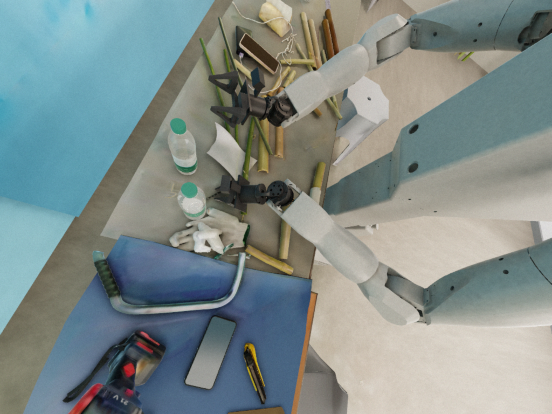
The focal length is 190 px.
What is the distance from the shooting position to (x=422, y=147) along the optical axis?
17.28 inches

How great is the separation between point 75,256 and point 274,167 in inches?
50.24

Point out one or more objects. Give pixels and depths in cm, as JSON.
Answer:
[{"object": "white paper sheet", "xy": [235, 161], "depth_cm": 65.1}, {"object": "phone", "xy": [205, 367], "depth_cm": 48.2}, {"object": "clear water bottle", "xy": [179, 143], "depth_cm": 42.9}, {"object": "cordless drill", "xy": [123, 400], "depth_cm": 29.0}, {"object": "brown bamboo tube", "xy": [335, 44], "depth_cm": 94.8}]

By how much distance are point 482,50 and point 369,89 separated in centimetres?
102.8

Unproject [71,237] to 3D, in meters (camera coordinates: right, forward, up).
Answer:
(-1.186, 1.078, -0.180)

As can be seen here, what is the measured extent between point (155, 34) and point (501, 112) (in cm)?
172.4

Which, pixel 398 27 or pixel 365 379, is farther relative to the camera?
pixel 365 379

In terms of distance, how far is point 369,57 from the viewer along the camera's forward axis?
0.581 metres

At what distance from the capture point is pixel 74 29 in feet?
2.395

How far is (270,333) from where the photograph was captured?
56.0 cm

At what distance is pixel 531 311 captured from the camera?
29.5cm

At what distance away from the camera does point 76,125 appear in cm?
88.2

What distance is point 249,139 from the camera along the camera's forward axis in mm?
672

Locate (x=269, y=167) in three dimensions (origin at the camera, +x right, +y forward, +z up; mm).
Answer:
(-25, 699, 147)

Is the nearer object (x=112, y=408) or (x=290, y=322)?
(x=112, y=408)

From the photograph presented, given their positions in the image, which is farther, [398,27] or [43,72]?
[43,72]

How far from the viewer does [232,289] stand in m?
0.539

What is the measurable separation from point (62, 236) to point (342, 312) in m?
1.977
